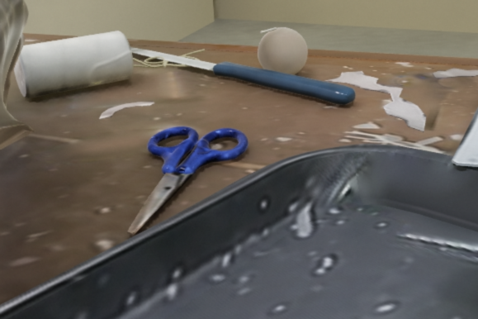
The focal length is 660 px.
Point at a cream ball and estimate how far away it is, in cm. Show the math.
Position in the image: (291, 54)
Edges: (258, 46), (307, 54)
Apparent size = √((307 - 258)² + (54 - 46)²) = 50 px
Physical size ≈ 3.4 cm
Depth = focal length · physical size / apparent size = 660 · 3.4 / 50 = 44.9 cm
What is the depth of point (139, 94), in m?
0.433
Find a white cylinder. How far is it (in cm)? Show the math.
Position in the image: (46, 73)
Edges: (95, 34), (105, 83)
Apparent size = √((105 - 95)² + (83 - 34)²) = 50 px
Physical size ≈ 3.3 cm
Depth = focal length · physical size / apparent size = 660 · 3.3 / 50 = 43.6 cm
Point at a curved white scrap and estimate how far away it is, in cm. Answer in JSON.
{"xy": [109, 114], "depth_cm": 39.2}
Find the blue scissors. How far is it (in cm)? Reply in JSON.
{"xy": [171, 186], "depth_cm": 29.3}
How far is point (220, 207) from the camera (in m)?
0.237
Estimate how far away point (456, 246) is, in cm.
23.8
